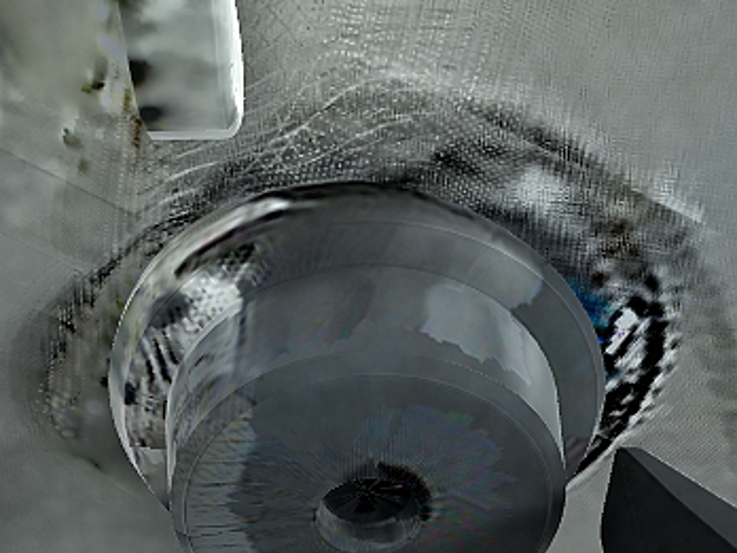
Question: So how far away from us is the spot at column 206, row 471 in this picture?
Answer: Its depth is about 104 mm.

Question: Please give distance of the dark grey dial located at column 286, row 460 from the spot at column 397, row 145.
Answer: Estimated: 39 mm.

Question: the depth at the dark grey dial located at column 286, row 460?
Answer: Roughly 104 mm from the viewpoint.

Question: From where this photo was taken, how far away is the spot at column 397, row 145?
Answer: Around 110 mm.

